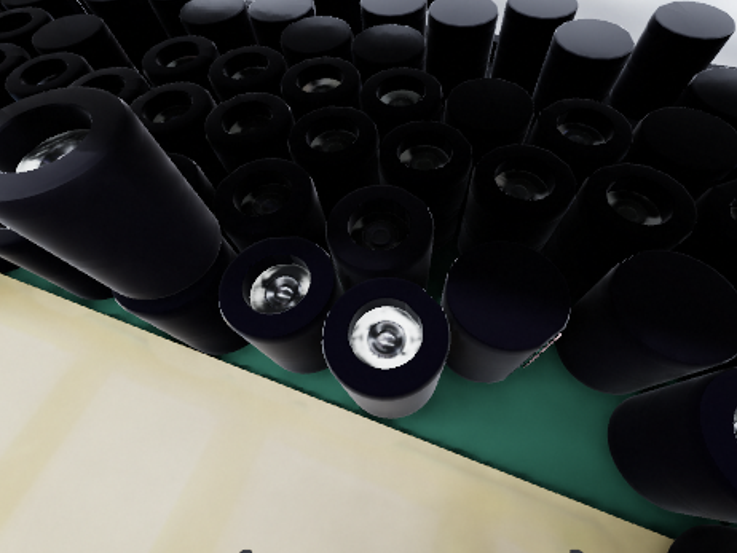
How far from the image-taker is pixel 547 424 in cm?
27.7

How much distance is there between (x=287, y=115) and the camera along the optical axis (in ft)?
1.158

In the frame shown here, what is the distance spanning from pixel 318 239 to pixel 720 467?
32.0 cm

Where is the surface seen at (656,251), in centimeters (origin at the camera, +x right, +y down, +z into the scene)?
(21.5, -1.8, 23.4)

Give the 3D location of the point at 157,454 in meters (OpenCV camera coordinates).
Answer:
(-0.164, 0.143, 0.276)

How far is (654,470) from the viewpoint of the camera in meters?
0.211

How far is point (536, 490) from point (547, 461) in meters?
0.042

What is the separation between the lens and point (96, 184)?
0.180 meters

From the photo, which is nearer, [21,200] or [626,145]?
[21,200]

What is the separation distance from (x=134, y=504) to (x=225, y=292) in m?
0.174

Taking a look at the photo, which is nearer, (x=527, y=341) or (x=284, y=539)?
(x=527, y=341)

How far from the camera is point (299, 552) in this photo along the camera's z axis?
0.232m

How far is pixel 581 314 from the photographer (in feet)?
0.855

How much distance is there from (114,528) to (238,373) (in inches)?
5.17

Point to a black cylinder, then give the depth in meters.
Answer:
(495,282), 0.235 meters

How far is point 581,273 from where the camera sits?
297 millimetres

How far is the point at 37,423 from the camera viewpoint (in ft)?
0.985

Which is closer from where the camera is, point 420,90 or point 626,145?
point 626,145
